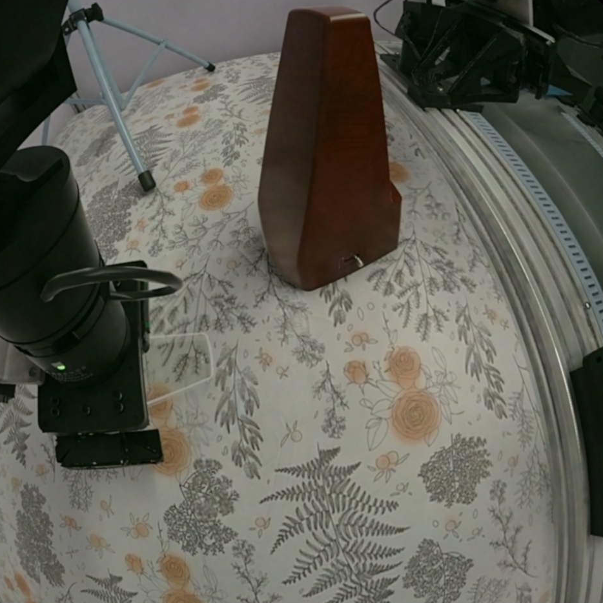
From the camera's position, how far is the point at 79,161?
1.283 ft

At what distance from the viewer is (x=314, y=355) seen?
0.228 metres

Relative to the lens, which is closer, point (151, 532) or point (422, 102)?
point (151, 532)

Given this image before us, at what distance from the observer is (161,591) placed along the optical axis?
14.2cm

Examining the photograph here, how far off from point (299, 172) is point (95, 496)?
1.003 ft

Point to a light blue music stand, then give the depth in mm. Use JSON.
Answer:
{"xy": [105, 84], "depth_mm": 250}

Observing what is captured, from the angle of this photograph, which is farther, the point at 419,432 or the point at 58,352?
the point at 419,432

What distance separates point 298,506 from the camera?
0.587 ft

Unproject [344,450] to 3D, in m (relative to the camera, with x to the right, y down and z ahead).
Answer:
(0.032, 0.107, 0.196)

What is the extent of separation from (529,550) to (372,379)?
0.225 metres

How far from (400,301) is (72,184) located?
237 millimetres

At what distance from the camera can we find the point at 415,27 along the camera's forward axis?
29.6cm

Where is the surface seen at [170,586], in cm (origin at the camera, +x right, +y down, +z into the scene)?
(-10.4, 23.0, 14.5)

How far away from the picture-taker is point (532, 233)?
0.271m

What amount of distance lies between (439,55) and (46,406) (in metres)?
0.346

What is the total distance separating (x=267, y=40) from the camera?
0.543 m

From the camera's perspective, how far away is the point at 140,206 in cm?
31.4

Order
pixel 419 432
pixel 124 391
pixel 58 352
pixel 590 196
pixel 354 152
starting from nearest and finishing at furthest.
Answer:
pixel 58 352
pixel 124 391
pixel 354 152
pixel 419 432
pixel 590 196
